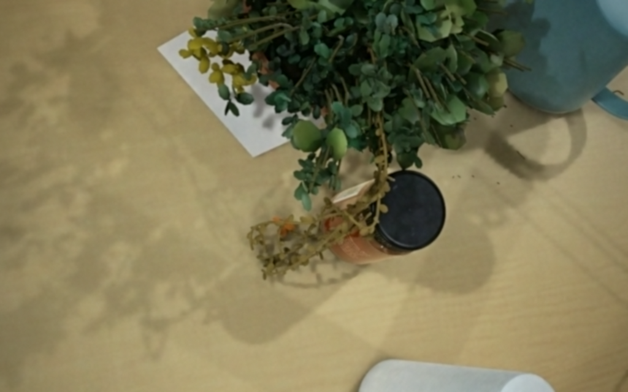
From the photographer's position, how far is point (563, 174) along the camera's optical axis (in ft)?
4.128

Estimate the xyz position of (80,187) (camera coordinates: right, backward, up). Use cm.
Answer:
(-21.4, -108.6, 0.8)

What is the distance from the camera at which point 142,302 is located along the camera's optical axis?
3.579 feet

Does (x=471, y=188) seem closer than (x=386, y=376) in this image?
No

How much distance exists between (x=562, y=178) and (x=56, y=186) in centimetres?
52.8

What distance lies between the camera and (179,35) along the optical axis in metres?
1.135

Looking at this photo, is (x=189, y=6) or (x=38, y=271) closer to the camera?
(x=38, y=271)

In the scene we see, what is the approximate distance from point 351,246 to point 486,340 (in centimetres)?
19.7

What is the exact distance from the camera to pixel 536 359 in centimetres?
121.8

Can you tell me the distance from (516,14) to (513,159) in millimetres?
152

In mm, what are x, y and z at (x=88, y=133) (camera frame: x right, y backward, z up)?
(-208, -1095, 58)

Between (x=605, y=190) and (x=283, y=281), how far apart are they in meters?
0.377

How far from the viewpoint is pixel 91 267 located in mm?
1080

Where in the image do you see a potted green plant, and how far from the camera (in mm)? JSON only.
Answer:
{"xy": [400, 56], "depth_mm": 987}

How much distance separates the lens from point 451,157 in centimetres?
121.7

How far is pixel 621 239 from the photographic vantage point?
1.271 metres

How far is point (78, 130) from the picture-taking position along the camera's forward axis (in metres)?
1.093

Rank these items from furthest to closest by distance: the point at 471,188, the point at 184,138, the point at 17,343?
the point at 471,188
the point at 184,138
the point at 17,343
